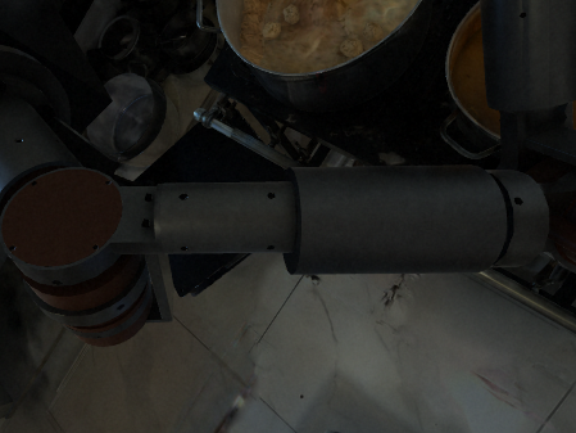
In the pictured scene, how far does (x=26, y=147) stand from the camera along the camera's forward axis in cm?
29.4

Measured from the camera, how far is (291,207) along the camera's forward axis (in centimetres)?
25.3

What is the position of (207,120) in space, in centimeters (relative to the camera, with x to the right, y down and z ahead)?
(-19.5, -22.2, 87.3)

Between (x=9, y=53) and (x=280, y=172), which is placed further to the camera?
(x=280, y=172)

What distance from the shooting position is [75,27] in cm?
99.9

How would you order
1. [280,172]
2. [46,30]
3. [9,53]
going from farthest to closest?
[280,172], [46,30], [9,53]

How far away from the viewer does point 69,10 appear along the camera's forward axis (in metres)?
0.962

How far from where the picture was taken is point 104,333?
306 mm

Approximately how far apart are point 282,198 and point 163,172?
3.937 feet

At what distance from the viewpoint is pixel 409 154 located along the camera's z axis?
732 mm

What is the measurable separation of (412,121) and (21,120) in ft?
2.459

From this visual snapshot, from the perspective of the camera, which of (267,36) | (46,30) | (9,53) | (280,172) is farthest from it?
(280,172)

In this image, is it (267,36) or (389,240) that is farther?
(267,36)

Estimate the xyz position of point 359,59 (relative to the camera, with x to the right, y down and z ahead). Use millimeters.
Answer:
(90, -225, 591)

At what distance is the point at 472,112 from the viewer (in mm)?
650

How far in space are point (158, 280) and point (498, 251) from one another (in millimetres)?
226

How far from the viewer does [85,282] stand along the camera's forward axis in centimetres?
25.0

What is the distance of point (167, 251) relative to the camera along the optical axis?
248 millimetres

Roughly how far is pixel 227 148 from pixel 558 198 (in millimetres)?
1099

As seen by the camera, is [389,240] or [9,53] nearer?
[389,240]

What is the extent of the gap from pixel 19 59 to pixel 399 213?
0.368m

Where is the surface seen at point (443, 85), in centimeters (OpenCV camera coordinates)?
(28.3, -26.1, 85.2)

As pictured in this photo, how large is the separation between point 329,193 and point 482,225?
92 millimetres
